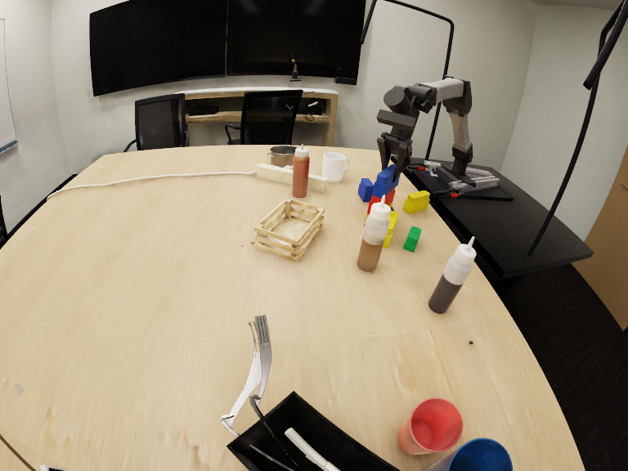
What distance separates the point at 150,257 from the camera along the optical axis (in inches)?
22.18

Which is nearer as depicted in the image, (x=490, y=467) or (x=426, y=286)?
(x=490, y=467)

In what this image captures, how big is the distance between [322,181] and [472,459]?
803 millimetres

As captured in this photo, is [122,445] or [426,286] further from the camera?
[426,286]

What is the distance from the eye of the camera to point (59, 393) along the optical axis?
257mm

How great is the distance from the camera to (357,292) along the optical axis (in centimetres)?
53.9

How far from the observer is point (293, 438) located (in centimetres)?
18.9

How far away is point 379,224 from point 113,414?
1.908 ft

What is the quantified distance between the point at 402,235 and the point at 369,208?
122 millimetres

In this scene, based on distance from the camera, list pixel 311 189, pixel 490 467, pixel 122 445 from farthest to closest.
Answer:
pixel 311 189 → pixel 122 445 → pixel 490 467

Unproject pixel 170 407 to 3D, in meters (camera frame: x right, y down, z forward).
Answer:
(-0.213, 0.256, 0.307)

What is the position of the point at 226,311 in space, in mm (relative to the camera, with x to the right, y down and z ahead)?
(-162, 140, 472)

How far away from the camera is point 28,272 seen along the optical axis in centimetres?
44.2

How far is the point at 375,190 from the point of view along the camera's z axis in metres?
0.673

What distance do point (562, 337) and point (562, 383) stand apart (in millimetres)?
404

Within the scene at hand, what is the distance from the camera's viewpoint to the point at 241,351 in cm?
40.8

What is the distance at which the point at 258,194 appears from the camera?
2.762 feet
